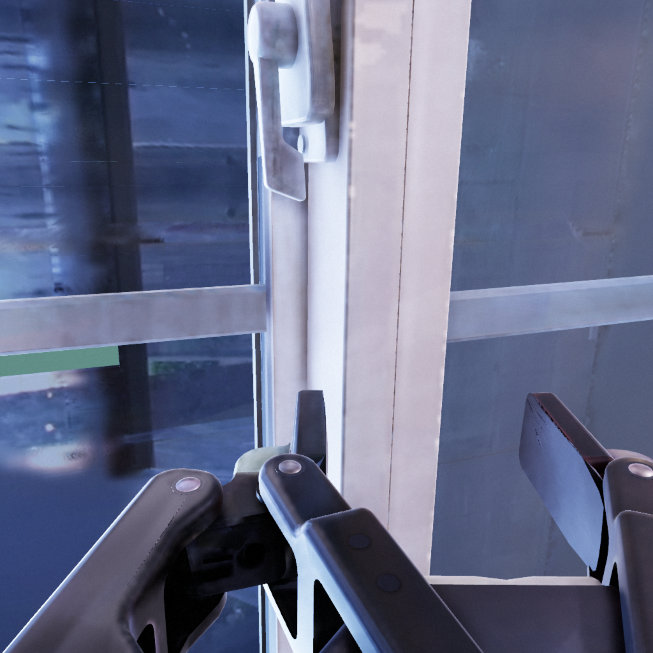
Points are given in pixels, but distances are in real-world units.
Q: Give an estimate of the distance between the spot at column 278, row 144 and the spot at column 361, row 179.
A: 2.4 centimetres.
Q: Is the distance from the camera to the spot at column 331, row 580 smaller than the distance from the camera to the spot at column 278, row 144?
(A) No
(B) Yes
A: (B) Yes
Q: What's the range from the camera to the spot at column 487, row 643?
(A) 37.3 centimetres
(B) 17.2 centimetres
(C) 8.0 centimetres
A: (C) 8.0 centimetres
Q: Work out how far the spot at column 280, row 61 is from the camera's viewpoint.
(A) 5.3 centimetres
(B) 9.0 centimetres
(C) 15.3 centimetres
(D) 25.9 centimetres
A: (C) 15.3 centimetres
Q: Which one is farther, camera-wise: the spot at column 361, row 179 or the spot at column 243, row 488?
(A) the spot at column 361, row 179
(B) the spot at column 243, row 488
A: (A) the spot at column 361, row 179
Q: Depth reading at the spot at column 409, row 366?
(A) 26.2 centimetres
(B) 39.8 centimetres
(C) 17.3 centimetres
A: (C) 17.3 centimetres
